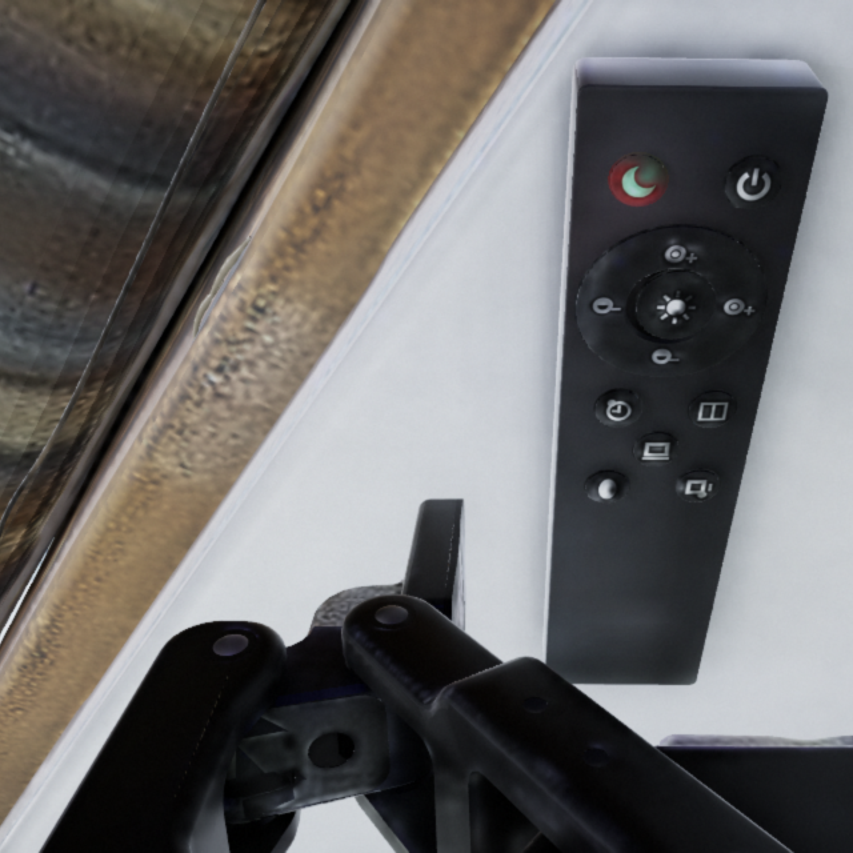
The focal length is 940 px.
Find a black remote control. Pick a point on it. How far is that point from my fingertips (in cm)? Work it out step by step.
Where the fingertips would meet: at (680, 521), depth ≈ 17.1 cm
Black remote control: at (652, 349), depth ≈ 17.1 cm
Forward = object depth - fingertip depth = 17.1 - 17.1 = 0.0 cm
Right of the fingertips ≈ -0.5 cm
Down from the fingertips ≈ -3.1 cm
Distance = √(forward² + right² + down²) = √(0.0² + (-0.5)² + (-3.1)²) = 3.1 cm
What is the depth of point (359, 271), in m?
0.220
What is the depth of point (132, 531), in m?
0.273
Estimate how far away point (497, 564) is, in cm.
23.2
